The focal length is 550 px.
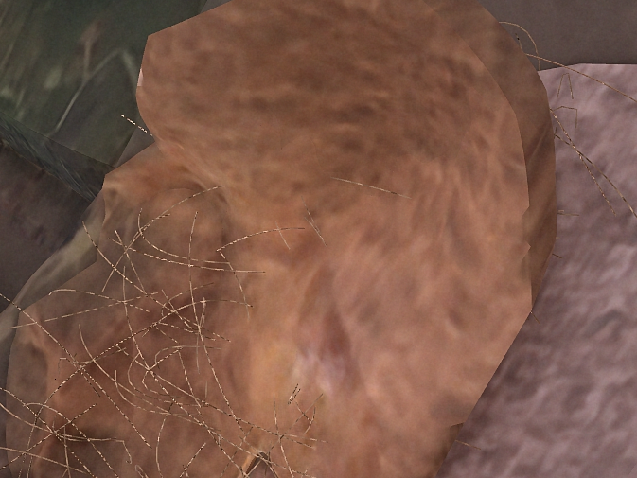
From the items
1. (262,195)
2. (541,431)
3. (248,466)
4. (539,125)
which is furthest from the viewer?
(262,195)

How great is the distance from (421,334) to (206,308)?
0.18 meters

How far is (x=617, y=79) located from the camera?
39.2cm

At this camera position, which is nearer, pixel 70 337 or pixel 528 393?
pixel 528 393

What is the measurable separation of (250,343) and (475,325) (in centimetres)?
16.0

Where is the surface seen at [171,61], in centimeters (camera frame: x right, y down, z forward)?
(-9.4, -11.4, 35.5)

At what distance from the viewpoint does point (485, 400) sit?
34.4 centimetres

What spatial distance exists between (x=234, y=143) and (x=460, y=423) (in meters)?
0.23

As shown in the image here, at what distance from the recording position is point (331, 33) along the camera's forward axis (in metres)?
0.33

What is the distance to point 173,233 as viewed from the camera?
44.2 cm

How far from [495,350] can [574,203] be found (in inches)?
5.91

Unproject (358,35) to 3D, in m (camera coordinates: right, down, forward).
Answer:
(0.024, -0.121, 0.328)

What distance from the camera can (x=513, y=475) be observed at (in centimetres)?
32.6

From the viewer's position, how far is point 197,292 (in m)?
0.42

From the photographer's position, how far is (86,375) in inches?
16.31

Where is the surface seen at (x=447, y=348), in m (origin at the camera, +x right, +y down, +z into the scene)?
(0.069, 0.059, 0.292)

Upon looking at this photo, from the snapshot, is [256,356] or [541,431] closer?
[541,431]

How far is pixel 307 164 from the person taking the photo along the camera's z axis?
0.39m

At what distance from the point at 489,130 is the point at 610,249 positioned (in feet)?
0.43

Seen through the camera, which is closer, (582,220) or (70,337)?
(582,220)

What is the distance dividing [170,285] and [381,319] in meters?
0.18

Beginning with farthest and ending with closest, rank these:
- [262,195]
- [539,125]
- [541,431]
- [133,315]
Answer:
[133,315]
[262,195]
[541,431]
[539,125]

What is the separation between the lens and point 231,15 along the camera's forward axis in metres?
0.33
